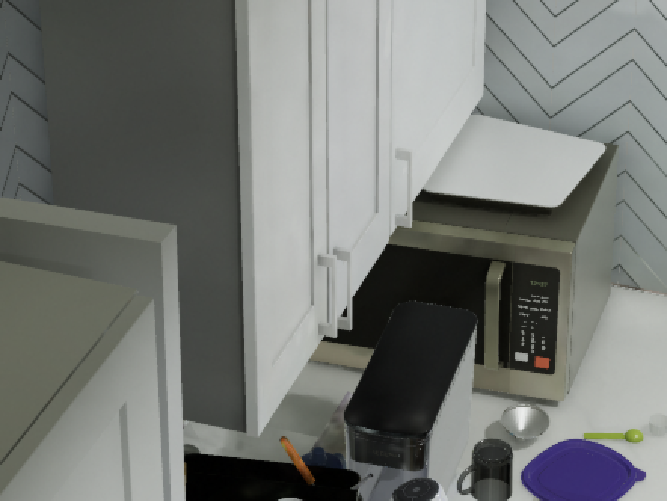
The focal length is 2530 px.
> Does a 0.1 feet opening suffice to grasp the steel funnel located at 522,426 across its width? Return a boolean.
False
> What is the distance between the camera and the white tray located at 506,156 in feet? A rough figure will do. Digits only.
15
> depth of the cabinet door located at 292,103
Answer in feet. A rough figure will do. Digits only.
12
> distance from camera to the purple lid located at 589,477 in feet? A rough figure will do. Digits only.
14
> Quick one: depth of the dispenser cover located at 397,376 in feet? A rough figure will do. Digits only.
13
